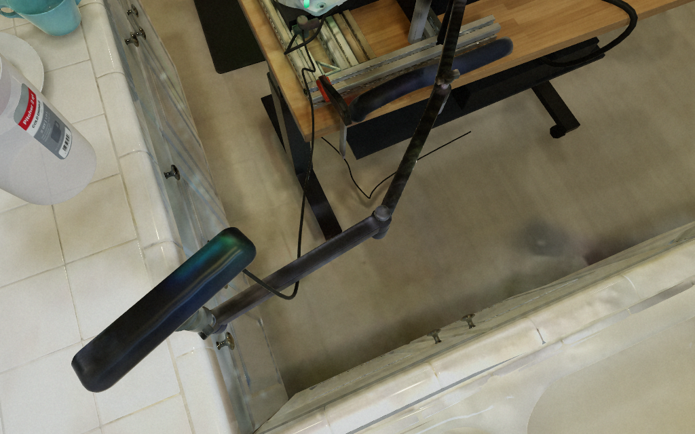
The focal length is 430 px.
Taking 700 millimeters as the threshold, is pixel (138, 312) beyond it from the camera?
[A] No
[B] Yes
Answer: [A] No
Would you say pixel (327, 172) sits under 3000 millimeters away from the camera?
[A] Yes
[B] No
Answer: [A] Yes
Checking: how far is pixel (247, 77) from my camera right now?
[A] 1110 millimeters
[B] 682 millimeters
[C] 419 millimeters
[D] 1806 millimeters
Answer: [D] 1806 millimeters
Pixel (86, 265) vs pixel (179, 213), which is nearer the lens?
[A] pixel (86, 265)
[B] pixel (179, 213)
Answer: [A] pixel (86, 265)
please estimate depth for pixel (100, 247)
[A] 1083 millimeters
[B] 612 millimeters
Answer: [B] 612 millimeters
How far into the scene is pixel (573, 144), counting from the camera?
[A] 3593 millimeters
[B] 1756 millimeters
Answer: [B] 1756 millimeters
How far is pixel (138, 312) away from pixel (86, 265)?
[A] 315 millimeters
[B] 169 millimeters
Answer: [A] 315 millimeters
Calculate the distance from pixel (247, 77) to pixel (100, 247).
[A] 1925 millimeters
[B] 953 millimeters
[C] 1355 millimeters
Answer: [C] 1355 millimeters
